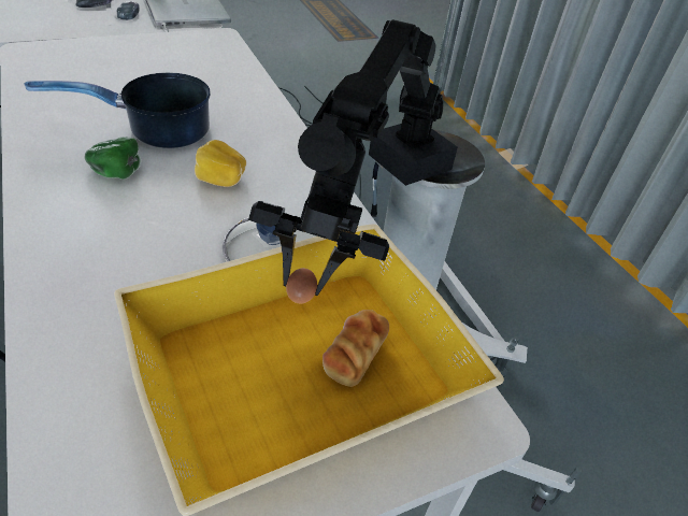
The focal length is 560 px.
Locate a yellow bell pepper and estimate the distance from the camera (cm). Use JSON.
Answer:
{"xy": [226, 166], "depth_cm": 101.6}

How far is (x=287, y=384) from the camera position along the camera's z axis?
2.402 feet

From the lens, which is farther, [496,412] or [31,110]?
[31,110]

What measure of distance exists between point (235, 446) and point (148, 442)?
0.106m

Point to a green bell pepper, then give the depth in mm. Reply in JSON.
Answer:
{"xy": [109, 155], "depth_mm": 992}

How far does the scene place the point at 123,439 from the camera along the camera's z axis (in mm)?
669

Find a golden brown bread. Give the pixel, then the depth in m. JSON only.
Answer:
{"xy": [354, 352], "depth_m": 0.726}

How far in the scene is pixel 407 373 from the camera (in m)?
0.762

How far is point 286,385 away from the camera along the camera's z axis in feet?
2.397

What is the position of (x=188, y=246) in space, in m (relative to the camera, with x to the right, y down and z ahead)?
(-0.256, -0.019, 0.924)

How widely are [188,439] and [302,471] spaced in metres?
0.139

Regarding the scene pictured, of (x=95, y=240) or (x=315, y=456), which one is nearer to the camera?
(x=315, y=456)

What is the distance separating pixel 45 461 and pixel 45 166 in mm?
616

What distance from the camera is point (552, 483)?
1438mm

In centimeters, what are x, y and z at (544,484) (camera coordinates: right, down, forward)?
(52.2, 58.9, 145.6)

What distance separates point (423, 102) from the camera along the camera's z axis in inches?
44.63

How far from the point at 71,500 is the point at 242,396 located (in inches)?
8.50

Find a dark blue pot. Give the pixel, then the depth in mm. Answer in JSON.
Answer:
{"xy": [163, 123], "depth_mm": 1082}

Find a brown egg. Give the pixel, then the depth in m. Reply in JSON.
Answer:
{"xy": [302, 288], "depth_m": 0.737}

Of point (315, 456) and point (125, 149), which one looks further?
point (125, 149)

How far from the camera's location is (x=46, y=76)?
1.301 meters

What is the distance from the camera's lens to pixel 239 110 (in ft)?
4.161
